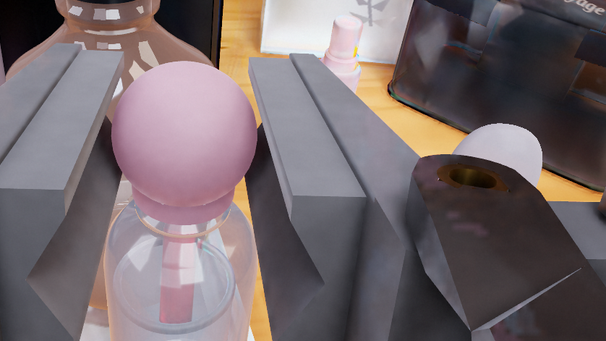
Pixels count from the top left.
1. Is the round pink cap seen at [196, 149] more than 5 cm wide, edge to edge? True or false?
False.
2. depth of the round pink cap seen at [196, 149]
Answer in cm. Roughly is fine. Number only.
10
